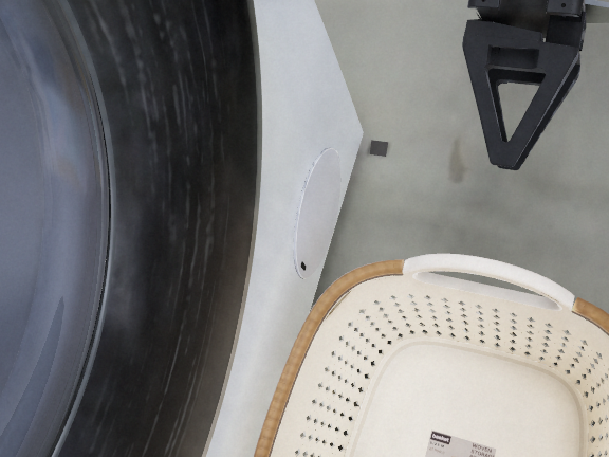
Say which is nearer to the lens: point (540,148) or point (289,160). Looks like point (289,160).
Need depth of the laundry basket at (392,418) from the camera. 0.607 metres, roughly.
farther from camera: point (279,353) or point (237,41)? The farther one is point (279,353).
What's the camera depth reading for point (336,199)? Point (336,199) sits about 0.639 metres away.
